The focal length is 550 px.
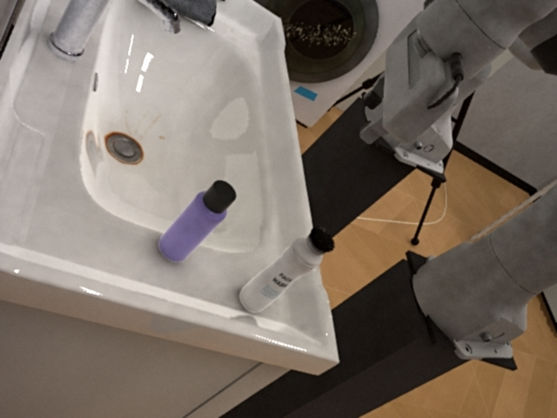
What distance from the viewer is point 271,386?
1.085 meters

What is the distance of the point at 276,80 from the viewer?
104.9cm

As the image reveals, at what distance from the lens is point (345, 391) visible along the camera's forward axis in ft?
3.132

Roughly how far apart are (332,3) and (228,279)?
1.718 metres

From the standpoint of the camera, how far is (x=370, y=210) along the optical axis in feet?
8.359

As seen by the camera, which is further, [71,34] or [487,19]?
[71,34]

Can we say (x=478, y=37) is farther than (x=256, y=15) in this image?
No

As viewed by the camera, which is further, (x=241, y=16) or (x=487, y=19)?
(x=241, y=16)

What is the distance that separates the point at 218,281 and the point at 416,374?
43.6cm

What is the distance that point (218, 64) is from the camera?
42.06 inches

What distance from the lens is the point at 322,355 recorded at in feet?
2.181

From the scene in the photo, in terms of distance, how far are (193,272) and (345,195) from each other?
61.0 centimetres

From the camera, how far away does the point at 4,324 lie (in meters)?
0.590

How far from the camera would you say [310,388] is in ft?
3.243

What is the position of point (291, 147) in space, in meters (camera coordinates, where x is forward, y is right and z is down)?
(0.926, 0.023, -0.104)

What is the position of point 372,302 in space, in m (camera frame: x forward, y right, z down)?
(0.933, 0.159, 0.159)

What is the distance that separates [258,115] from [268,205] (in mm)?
217
